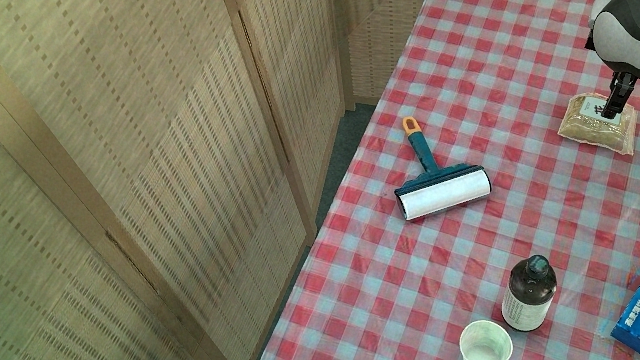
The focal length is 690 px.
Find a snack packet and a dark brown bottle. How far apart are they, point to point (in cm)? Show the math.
Snack packet: at (579, 129), depth ≈ 123.6 cm
Dark brown bottle: at (534, 297), depth ≈ 96.7 cm
Gap in the image plane ≈ 30.2 cm
Depth gap = 123.6 - 96.7 = 26.9 cm
Total distance = √(gap in the image plane² + depth gap²) = √(30.2² + 26.9²) = 40.4 cm
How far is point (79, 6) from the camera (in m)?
0.907
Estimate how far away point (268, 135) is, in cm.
156.1
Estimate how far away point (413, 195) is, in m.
1.196
